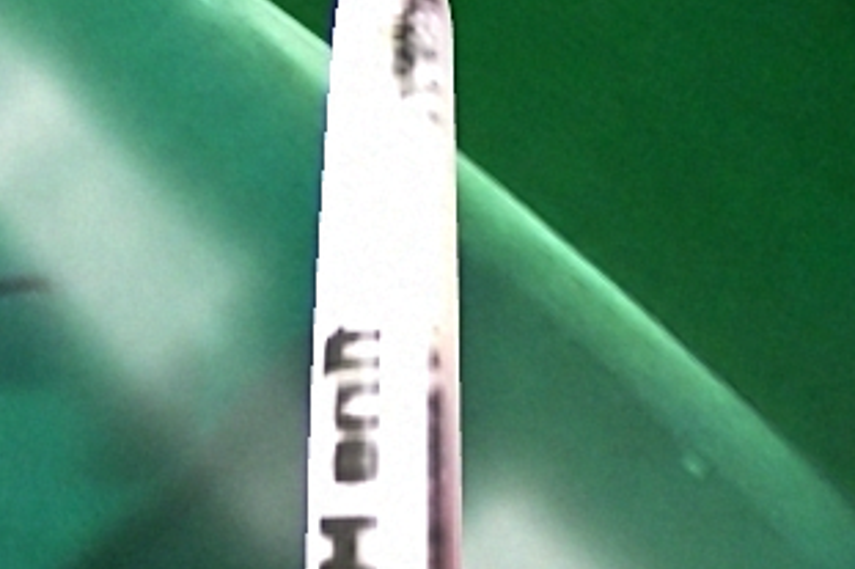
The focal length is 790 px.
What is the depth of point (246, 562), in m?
0.158
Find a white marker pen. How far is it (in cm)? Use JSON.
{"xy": [383, 191], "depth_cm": 8.7}
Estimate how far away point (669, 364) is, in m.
0.173
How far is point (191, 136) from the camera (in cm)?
19.0
